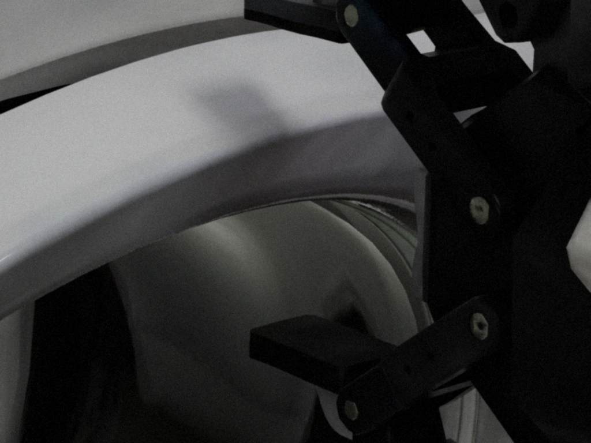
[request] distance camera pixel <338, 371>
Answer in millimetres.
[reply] 477mm
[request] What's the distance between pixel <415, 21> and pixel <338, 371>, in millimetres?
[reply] 86mm
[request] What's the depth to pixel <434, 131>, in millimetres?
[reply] 424mm
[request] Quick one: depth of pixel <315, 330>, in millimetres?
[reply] 503mm
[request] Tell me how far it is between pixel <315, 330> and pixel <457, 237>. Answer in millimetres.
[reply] 78mm
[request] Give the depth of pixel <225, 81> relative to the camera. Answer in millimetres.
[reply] 514mm
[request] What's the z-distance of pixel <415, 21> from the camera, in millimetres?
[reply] 451mm
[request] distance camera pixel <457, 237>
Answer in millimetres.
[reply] 435mm
